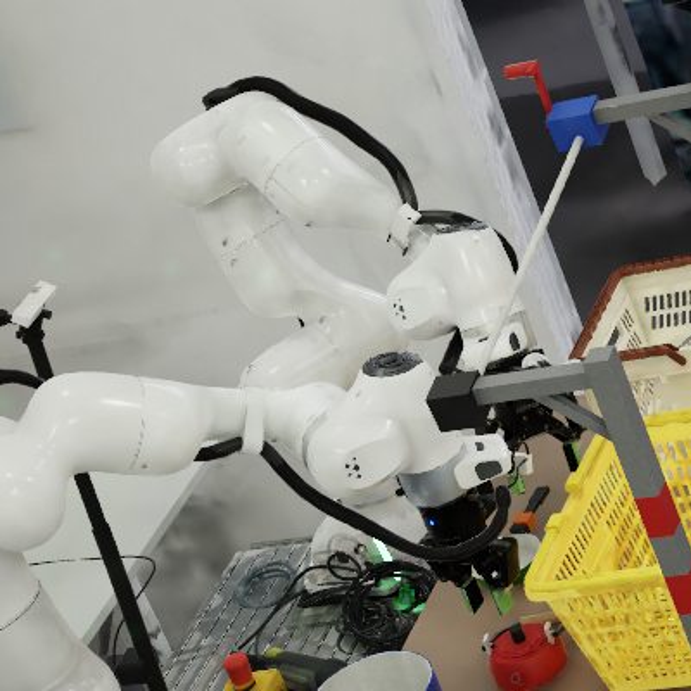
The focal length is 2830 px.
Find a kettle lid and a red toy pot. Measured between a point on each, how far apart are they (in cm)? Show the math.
Kettle lid: at (529, 643), depth ~ 345.2 cm
Red toy pot: at (529, 674), depth ~ 343.2 cm
Offset in the image plane ~ 3.6 cm
Depth offset = 345.2 - 343.2 = 2.0 cm
Straight-line distance = sqrt(offset in the image plane**2 + depth offset**2) = sqrt(3.6**2 + 2.0**2) = 4.1 cm
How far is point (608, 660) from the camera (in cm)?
333.6
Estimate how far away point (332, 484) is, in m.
3.22
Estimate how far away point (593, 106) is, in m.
3.31
